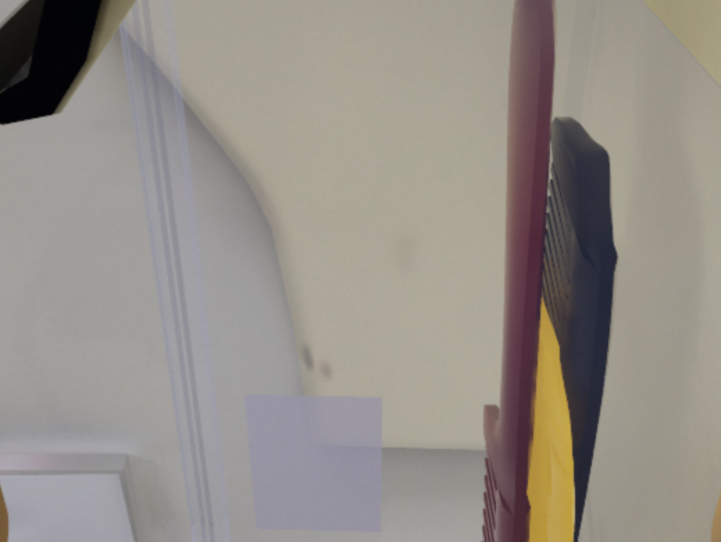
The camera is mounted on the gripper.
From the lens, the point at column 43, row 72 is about 65mm away.
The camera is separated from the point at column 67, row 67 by 65mm.
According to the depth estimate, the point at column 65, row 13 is 63mm from the camera.
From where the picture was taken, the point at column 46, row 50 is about 64mm away.
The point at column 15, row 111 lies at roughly 66mm from the camera.
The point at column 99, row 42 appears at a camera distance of 65mm.
